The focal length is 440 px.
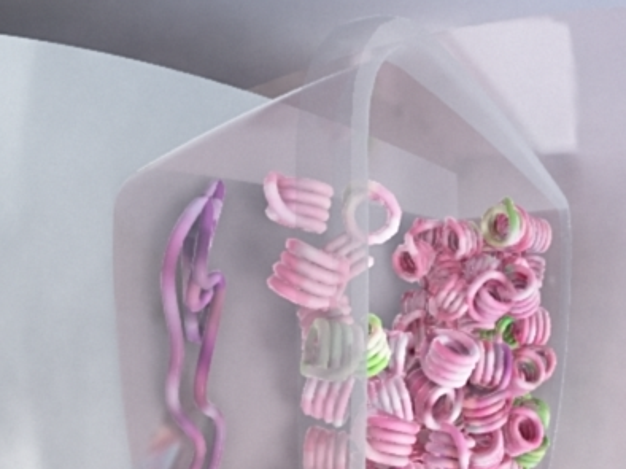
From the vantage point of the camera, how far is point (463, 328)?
1.163ft

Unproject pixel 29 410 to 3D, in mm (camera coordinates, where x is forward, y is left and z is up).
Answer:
(148, 122, -70)

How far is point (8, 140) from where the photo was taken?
0.15 m

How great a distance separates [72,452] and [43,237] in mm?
97

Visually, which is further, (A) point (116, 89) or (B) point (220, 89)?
(B) point (220, 89)

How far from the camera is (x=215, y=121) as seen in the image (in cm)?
24.0

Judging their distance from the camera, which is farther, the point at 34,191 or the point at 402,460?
the point at 402,460

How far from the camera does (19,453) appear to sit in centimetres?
14.0

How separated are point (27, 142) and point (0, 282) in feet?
0.20

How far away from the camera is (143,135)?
204 millimetres

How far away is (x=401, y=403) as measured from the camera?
27.3cm

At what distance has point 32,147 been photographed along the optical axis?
15.9 cm

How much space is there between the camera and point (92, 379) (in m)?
0.17

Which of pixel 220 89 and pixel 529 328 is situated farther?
pixel 529 328

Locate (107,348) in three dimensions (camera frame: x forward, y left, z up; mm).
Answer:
(182, 96, -50)

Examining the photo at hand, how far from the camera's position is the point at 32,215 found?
0.520 ft

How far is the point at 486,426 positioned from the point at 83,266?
0.27 metres

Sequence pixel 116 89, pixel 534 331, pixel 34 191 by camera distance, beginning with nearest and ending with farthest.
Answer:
1. pixel 34 191
2. pixel 116 89
3. pixel 534 331

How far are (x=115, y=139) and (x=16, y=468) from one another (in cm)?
15.6

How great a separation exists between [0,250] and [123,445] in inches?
4.29

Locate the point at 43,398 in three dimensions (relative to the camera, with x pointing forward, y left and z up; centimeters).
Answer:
(15.4, 11.7, -6.6)

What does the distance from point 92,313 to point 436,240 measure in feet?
1.05

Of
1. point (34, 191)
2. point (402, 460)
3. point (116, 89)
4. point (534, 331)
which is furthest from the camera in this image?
point (534, 331)
